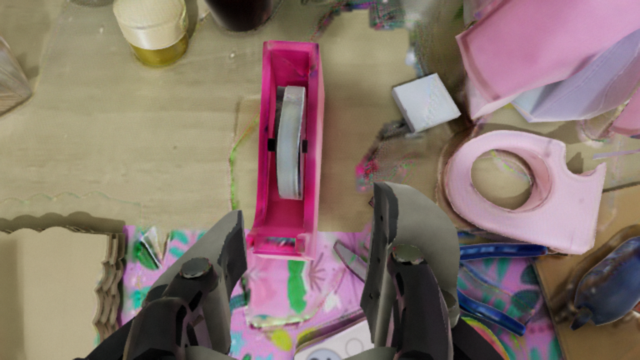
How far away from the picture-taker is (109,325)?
0.262 meters

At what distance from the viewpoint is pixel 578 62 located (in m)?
0.191

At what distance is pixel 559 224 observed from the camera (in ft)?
0.839

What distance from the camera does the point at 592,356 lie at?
0.255 metres

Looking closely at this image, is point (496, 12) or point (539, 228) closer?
point (496, 12)

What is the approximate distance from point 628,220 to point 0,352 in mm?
565

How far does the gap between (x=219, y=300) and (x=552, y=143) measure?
12.20 inches

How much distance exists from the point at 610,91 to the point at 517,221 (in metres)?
0.120

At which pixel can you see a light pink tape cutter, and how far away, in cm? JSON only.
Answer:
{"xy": [571, 220], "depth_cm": 25.6}

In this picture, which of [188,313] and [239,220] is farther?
[239,220]

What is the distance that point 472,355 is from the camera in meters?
0.071

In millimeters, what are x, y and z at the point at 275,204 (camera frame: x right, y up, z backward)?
(-39, -22, -261)

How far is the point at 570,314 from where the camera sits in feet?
0.858

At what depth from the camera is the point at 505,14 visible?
0.643 ft

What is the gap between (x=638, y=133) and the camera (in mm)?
235

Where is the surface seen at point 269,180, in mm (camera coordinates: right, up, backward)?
(-46, 0, -272)

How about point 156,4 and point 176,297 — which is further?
point 156,4

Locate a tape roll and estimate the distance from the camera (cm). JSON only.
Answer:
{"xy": [288, 117], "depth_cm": 19.0}

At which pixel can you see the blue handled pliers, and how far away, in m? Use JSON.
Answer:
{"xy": [483, 249], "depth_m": 0.266}

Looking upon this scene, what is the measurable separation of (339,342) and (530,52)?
10.41 inches
